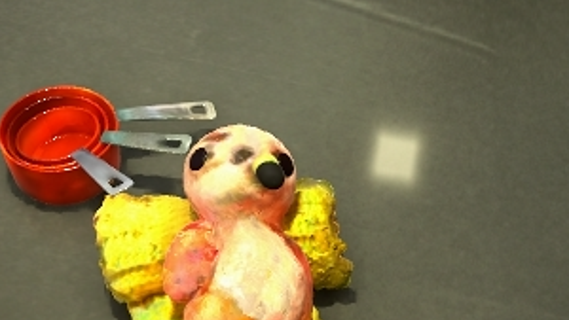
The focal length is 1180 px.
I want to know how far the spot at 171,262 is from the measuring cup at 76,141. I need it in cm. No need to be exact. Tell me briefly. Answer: Straight line: 21 cm.
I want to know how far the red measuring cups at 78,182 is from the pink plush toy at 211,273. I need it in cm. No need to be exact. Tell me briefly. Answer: Straight line: 17 cm.
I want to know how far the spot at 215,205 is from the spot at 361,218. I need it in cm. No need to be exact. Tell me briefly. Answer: Straight line: 16 cm.
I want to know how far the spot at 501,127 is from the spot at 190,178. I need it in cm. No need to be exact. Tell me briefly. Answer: Straight line: 31 cm.
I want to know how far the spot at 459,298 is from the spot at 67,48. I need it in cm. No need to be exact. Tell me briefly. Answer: Straight line: 43 cm.
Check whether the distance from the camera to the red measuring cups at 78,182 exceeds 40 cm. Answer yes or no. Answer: Yes.
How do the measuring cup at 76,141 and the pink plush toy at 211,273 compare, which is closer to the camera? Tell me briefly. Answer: It looks like the pink plush toy is nearer.
